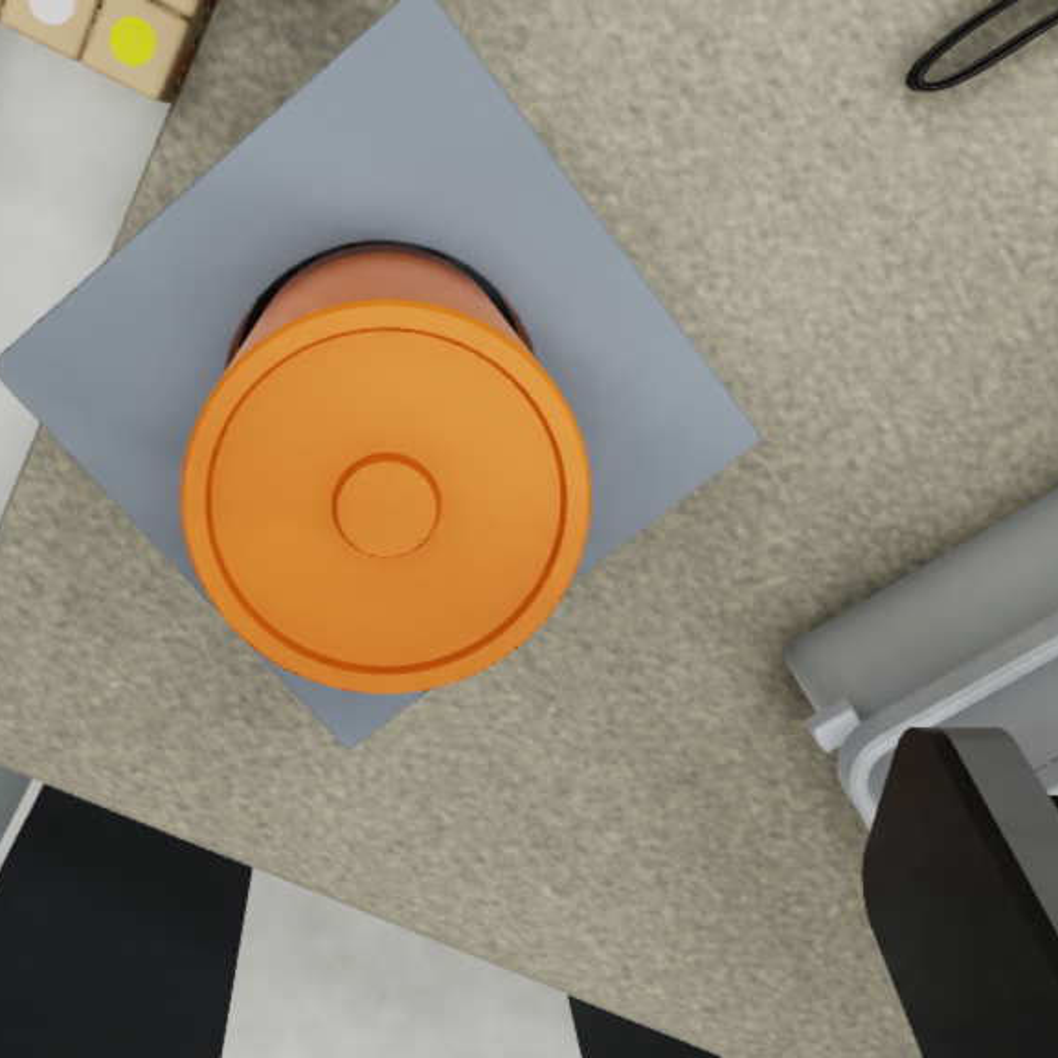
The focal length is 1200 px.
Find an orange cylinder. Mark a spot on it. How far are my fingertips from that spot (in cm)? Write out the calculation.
Where the fingertips would meet: at (386, 752), depth ~ 10.8 cm
Orange cylinder: at (322, 548), depth ~ 14.4 cm
Forward = object depth - fingertip depth = 14.4 - 10.8 = 3.6 cm
Right of the fingertips ~ -0.8 cm
Down from the fingertips ~ -1.8 cm
Total distance = sqrt(forward**2 + right**2 + down**2) = sqrt(3.6**2 + (-0.8)**2 + (-1.8)**2) = 4.1 cm
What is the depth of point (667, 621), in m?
0.30
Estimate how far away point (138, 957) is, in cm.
63.6
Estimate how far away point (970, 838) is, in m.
0.09
